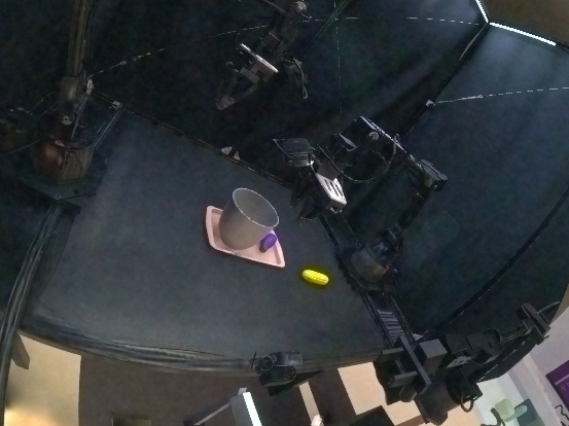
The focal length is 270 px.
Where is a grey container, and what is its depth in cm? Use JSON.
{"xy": [235, 221], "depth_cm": 55.7}
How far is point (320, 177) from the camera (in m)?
0.49
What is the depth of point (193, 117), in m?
0.88
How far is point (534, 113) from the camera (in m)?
0.68
